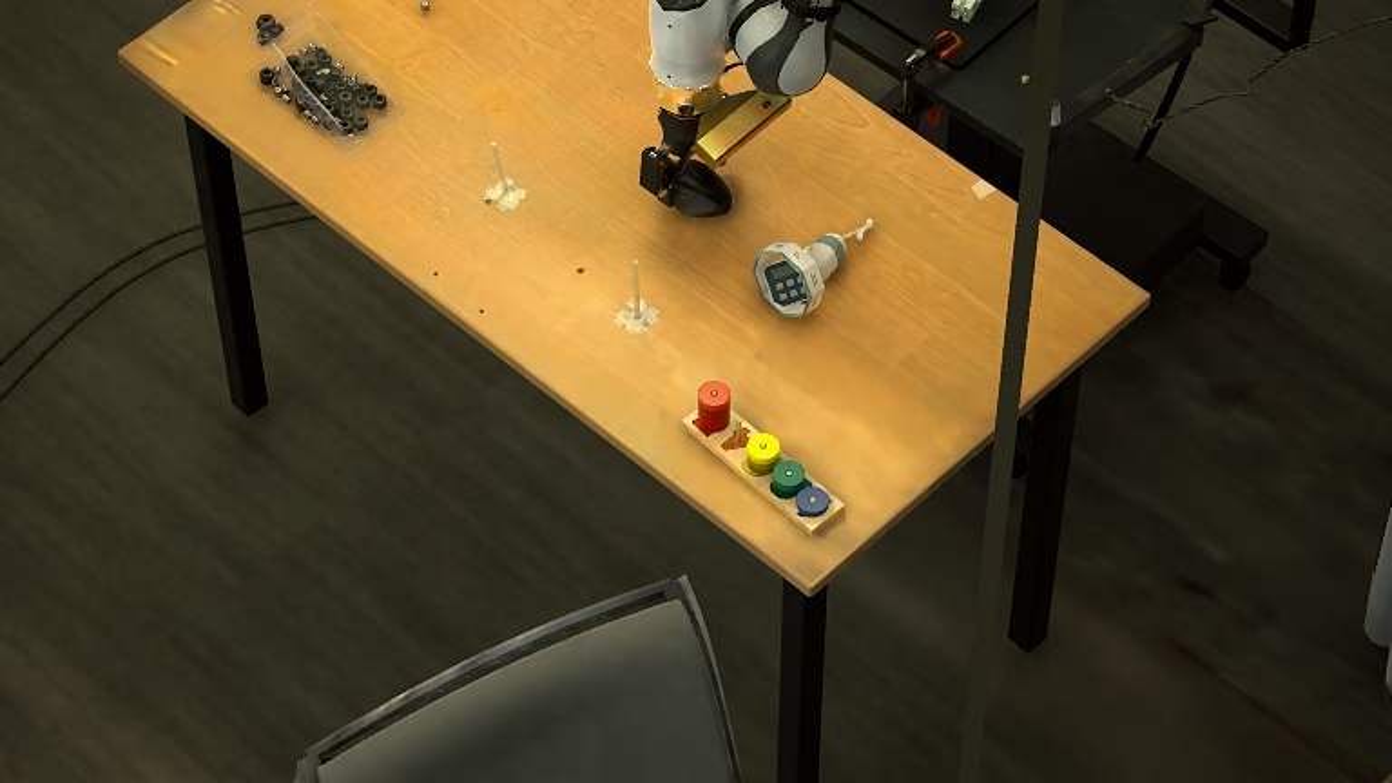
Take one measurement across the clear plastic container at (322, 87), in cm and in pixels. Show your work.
Real size ≈ 19.3 cm
Edge pixels: (267, 23), (367, 139)
Size in the image = √((367 - 267)² + (139 - 23)²) = 153 px
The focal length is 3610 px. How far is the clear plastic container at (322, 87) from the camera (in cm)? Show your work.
Distance = focal length · real size / size in the image = 3610 · 19.3 / 153 = 455.4 cm
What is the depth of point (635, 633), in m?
3.71
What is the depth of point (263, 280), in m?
5.31
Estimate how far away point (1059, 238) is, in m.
4.38
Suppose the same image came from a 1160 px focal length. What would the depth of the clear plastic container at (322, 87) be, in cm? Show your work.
Distance = focal length · real size / size in the image = 1160 · 19.3 / 153 = 146.3 cm
